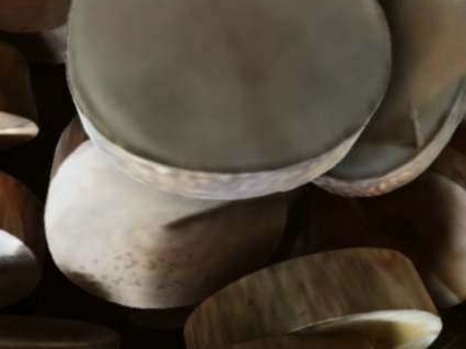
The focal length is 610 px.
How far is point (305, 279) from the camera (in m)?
0.15
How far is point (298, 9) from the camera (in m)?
0.15
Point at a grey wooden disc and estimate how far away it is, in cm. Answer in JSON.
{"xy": [216, 106], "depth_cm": 13.5}
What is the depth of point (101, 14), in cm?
14.5
